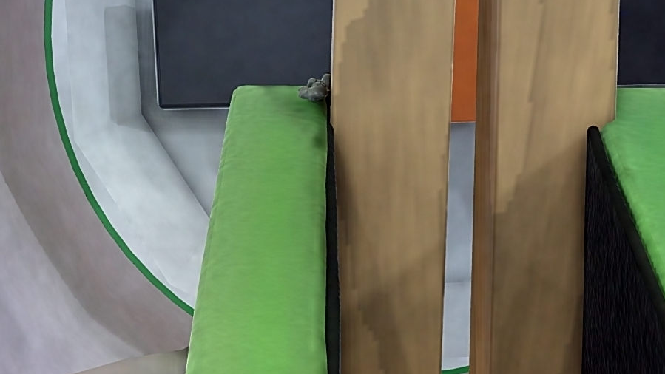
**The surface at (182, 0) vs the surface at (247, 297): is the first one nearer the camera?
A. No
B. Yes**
A

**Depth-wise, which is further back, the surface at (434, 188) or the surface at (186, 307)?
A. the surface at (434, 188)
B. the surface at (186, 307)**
B

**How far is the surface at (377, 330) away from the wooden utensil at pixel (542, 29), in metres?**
0.023 metres

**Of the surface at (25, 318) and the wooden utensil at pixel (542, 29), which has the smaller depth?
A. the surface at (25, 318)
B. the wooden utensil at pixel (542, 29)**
B

